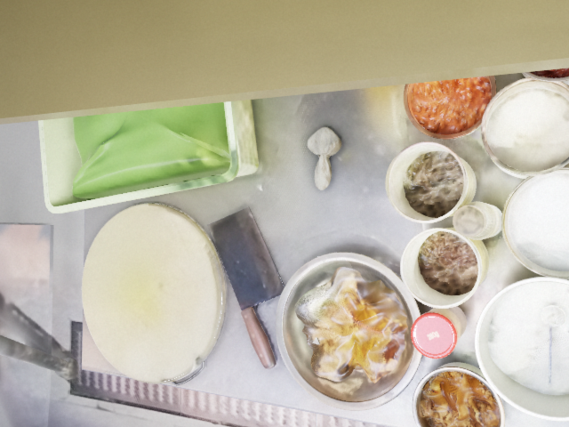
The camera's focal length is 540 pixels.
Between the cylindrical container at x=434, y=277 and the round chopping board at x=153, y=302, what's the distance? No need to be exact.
Best guess: 23 inches.
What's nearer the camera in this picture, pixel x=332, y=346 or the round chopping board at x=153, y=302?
It's pixel x=332, y=346.
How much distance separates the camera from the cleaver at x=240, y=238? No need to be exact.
42 inches, roughly.
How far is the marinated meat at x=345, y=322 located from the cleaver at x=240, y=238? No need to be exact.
Somewhere around 10 inches.
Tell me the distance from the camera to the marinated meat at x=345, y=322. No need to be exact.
The camera is 38 inches from the marinated meat at x=345, y=322.
